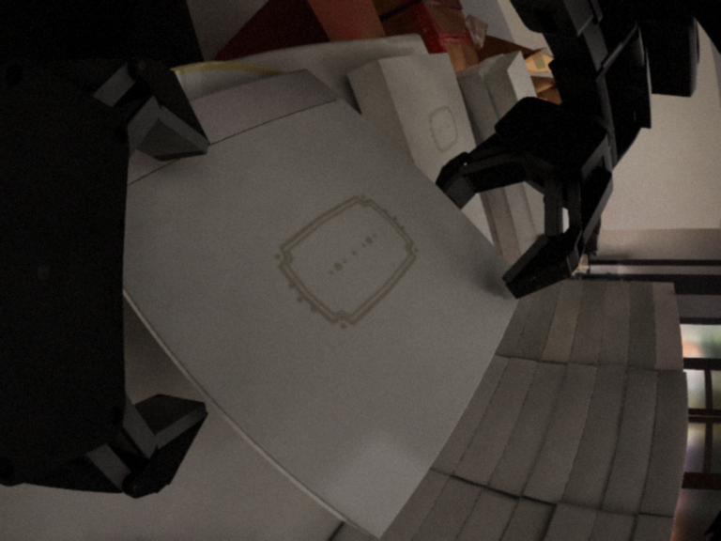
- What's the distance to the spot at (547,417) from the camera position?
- 33.3 cm
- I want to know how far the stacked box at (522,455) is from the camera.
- 31.0 cm
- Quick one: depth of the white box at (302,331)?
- 13.9 cm
